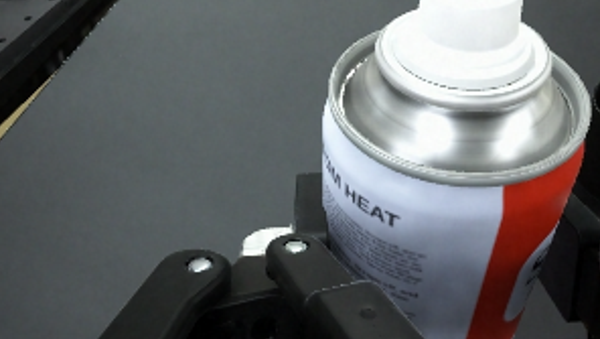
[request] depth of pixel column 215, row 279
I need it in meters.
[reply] 0.114 m
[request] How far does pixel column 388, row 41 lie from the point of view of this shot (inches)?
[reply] 4.7 in
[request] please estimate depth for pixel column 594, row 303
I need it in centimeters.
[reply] 12.9 cm
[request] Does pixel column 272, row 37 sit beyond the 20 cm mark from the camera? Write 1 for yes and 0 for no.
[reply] 1
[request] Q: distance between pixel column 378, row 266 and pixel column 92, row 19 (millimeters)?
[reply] 429 mm
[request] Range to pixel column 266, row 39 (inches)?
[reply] 16.6 in
